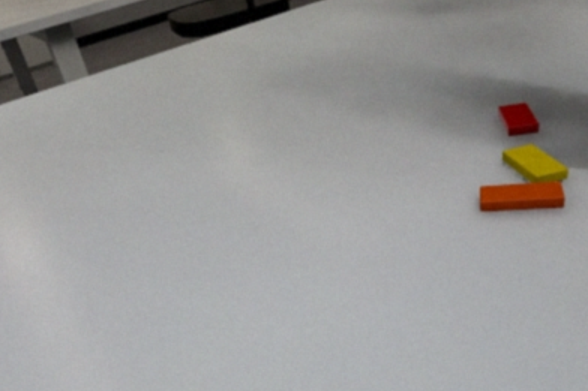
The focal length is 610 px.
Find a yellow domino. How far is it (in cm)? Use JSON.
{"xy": [533, 159], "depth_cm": 36.6}
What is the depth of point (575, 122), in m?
0.415
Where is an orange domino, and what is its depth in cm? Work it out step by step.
Pixel: (540, 194)
Endpoints: (480, 199), (563, 194)
Size in pixels = sqrt((563 - 480)^2 + (199 - 194)^2) = 83 px
Physical size: about 4.3 cm
Distance from the camera = focal length * physical size / size in pixels = 610 * 4.3 / 83 = 31.6 cm
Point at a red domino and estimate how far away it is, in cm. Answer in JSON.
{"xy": [512, 116], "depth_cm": 42.7}
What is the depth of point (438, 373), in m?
0.245
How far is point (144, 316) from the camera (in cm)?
32.2
